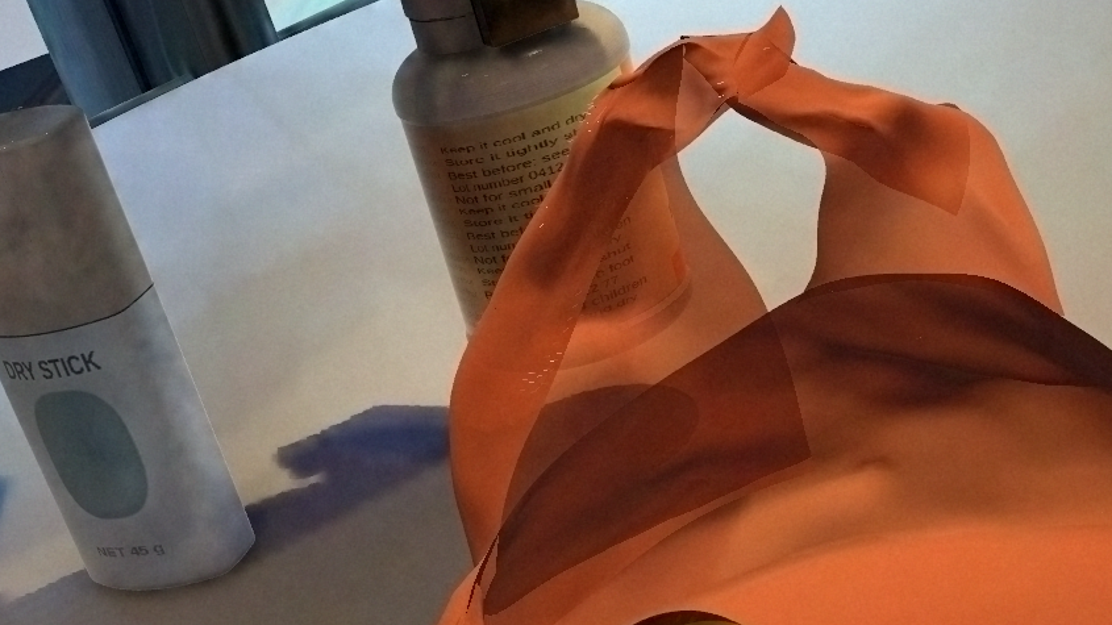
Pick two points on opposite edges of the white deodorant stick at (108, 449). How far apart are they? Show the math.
Actual size ≈ 4.5 cm
Edge pixels: (43, 476), (205, 411)
Size in the image = √((205 - 43)² + (476 - 411)²) = 175 px
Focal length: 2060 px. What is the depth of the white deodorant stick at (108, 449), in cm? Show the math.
Depth = focal length · actual size / size in the image = 2060 · 4.5 / 175 = 53.0 cm
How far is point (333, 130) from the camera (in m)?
0.829
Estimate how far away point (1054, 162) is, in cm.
58.1
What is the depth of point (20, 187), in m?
0.461
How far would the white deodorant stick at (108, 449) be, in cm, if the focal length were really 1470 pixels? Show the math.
Depth = focal length · actual size / size in the image = 1470 · 4.5 / 175 = 37.8 cm
